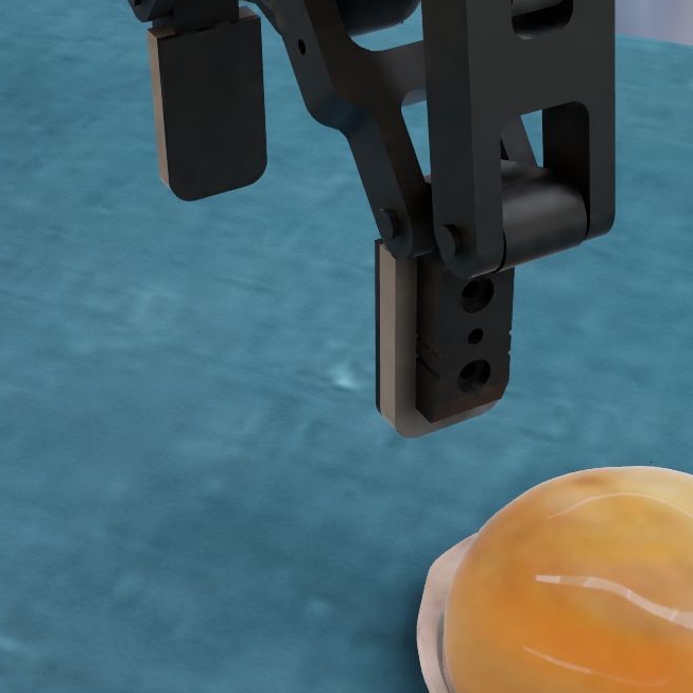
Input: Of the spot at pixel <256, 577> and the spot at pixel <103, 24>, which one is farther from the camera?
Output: The spot at pixel <103, 24>.
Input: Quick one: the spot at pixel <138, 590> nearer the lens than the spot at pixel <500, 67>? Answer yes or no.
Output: No.
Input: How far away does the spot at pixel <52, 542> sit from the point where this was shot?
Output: 39.7 centimetres.
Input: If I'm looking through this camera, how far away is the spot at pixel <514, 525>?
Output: 33.9 centimetres.
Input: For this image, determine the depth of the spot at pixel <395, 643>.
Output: 36.8 centimetres.
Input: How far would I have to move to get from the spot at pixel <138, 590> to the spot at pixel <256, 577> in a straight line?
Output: 2.6 centimetres.
